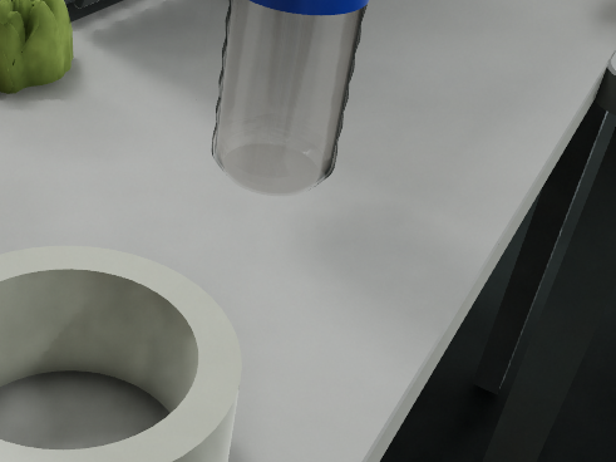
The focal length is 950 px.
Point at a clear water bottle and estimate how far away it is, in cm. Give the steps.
Pixel: (284, 113)
Edge pixels: (221, 72), (348, 84)
Size in the image = √((348 - 221)² + (84 - 72)²) = 128 px
Real size ≈ 5.7 cm
Depth = focal length · real size / size in the image = 950 · 5.7 / 128 = 42.3 cm
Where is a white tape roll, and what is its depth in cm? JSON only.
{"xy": [37, 323], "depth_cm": 32.3}
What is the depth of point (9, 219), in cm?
41.2
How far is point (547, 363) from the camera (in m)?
0.745
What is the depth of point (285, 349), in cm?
36.2
